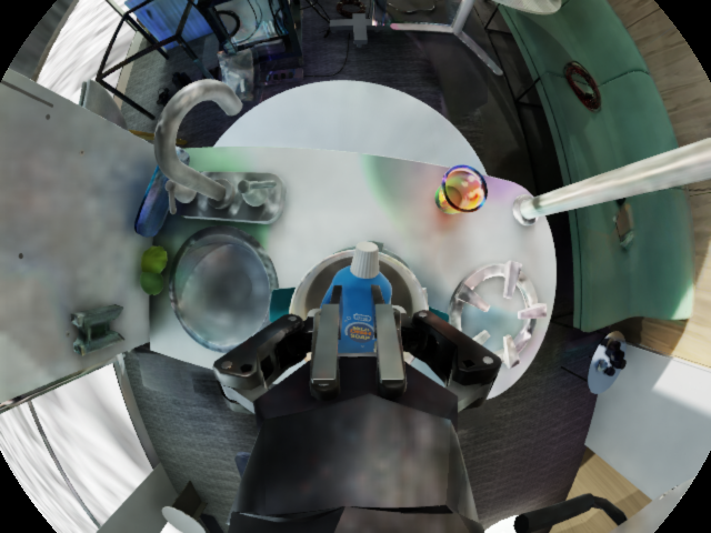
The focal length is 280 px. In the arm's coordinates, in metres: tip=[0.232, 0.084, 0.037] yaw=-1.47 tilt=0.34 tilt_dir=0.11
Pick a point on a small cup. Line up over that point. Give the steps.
Small cup: pixel (466, 180)
Spot straight below the gripper: (356, 294)
Offset right in the picture ≈ 0.124 m
Offset up in the picture ≈ 0.119 m
Picture right, in the arm's axes = (cos(yaw), sin(yaw)) = (cos(-1.47), sin(-1.47)) = (0.101, -0.995)
Picture up, in the arm's axes = (-sin(yaw), cos(yaw)) = (0.995, 0.101)
Move = offset right · picture right + offset up · picture up = 0.124 · (0.101, -0.995) + 0.119 · (0.995, 0.101) = (0.131, -0.111) m
Target = tip + move = (0.232, 0.084) + (0.131, -0.111) = (0.363, -0.027) m
Length of the move = √(0.131² + (-0.111)²) = 0.172 m
Lined up before moving (within 0.02 m)? 0.172 ≥ 0.02, so no
